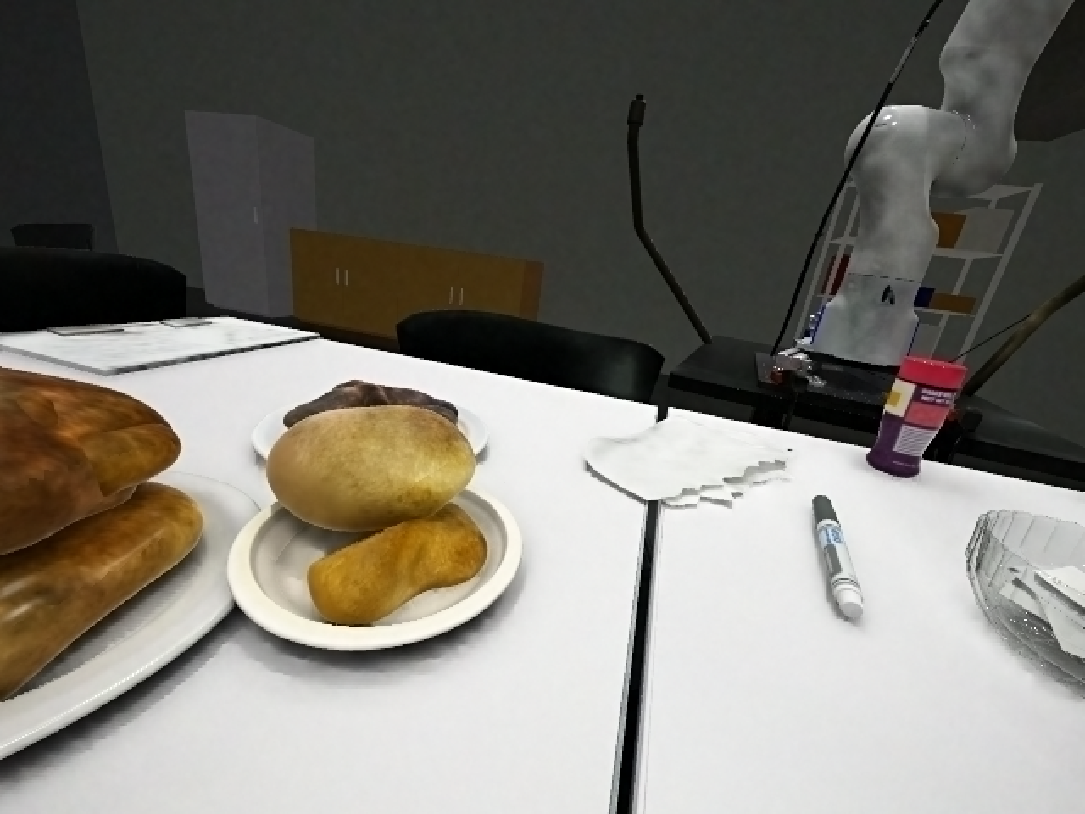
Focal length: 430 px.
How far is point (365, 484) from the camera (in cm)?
20.7
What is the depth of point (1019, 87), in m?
0.604
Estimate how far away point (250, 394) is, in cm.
44.3
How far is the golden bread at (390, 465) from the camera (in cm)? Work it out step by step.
Physical size ≈ 10.5 cm
Edges: (266, 477), (474, 458)
Size in pixels = √((474 - 266)² + (477 - 458)²) = 209 px
Distance = focal length × physical size / size in pixels = 430 × 10.5 / 209 = 21.6 cm
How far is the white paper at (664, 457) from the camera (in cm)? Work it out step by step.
Physical size ≈ 15.0 cm
Edges: (591, 438), (752, 481)
Size in pixels = √((752 - 591)² + (481 - 438)²) = 167 px
Distance = focal length × physical size / size in pixels = 430 × 15.0 / 167 = 38.6 cm
